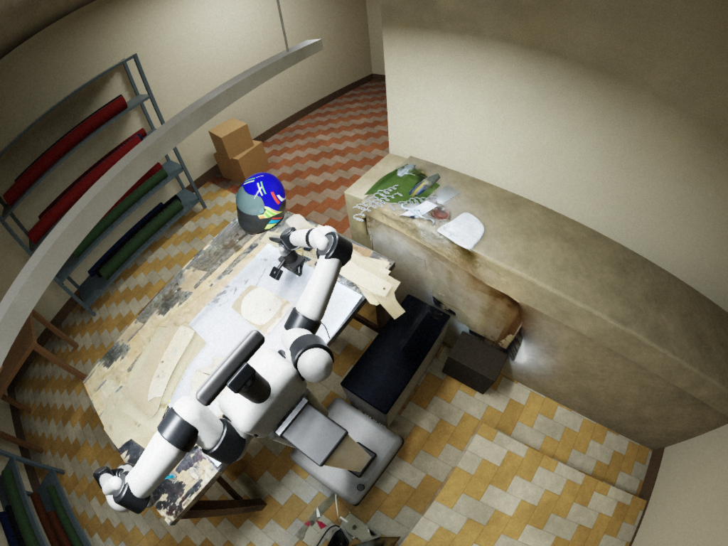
1. Given the point at (612, 111) and the low box at (473, 355), return the one closer to the camera. Return JSON.
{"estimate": "point at (612, 111)"}
2. How far is the point at (486, 157) from where the picture was taken, in feet? Return JSON.
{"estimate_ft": 4.7}
3. What is the distance between the camera and the colorful helmet at (266, 195), in feet? Return JSON.
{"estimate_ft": 4.6}
